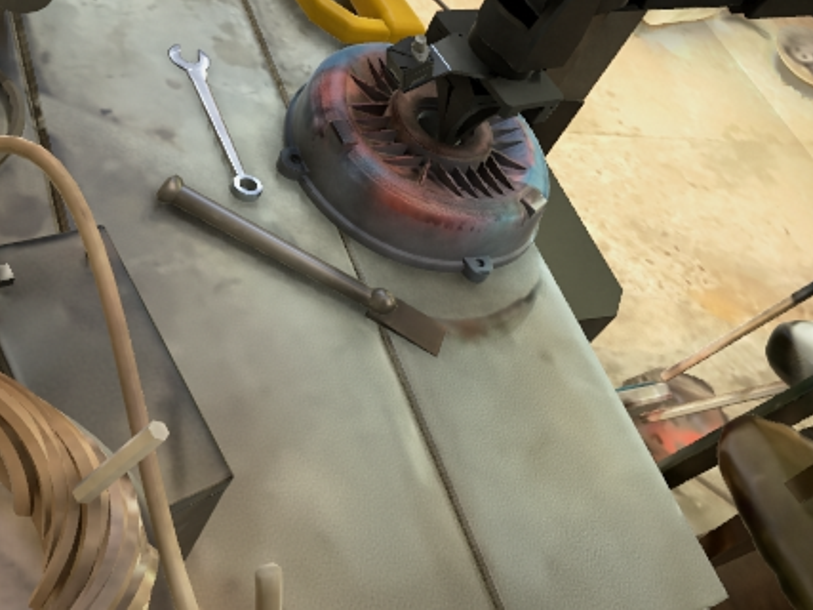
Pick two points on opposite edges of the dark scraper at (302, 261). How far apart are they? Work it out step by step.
Real span ≈ 22.0 cm
Edge pixels: (164, 184), (442, 340)
Span in the image = sqrt((442 - 164)^2 + (340 - 184)^2) = 319 px
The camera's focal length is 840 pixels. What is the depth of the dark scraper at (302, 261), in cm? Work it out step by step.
Distance = focal length * real span / span in the image = 840 * 22.0 / 319 = 57.9 cm
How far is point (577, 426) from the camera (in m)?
0.635
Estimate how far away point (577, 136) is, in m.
2.581
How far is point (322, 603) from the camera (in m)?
0.459
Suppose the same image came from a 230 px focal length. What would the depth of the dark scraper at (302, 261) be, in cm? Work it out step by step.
Distance = focal length * real span / span in the image = 230 * 22.0 / 319 = 15.9 cm
